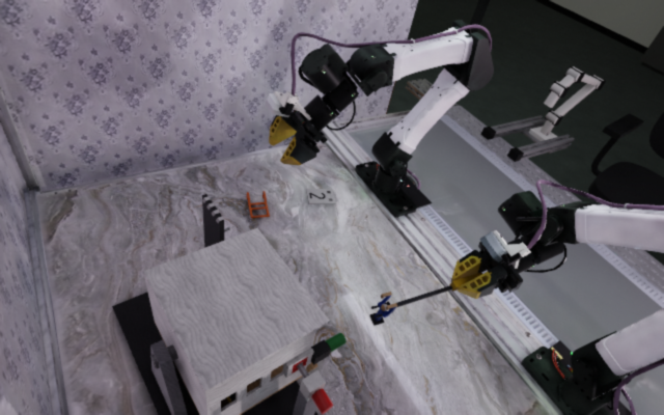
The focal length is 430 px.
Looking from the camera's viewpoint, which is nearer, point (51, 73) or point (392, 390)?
point (392, 390)

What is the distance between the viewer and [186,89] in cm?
101.0

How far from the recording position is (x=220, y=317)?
55.6 cm

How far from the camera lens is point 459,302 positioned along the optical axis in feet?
3.008

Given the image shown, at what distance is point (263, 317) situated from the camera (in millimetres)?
565

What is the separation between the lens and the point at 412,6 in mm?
1184

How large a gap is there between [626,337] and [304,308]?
0.490m

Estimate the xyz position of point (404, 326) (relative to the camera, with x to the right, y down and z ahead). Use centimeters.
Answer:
(14.1, 23.2, 83.8)

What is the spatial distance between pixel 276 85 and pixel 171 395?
2.625ft

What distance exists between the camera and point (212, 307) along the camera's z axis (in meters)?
0.565

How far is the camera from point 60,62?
0.839 metres

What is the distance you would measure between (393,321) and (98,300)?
54.9cm

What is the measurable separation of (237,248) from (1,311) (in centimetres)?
30.0

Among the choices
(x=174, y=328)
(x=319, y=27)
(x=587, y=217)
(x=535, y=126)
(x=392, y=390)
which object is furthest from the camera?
(x=535, y=126)

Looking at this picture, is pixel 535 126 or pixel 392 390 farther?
pixel 535 126

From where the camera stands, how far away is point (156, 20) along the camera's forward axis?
34.50 inches

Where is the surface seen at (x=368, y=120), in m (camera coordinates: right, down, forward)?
(0.118, -0.277, 1.369)
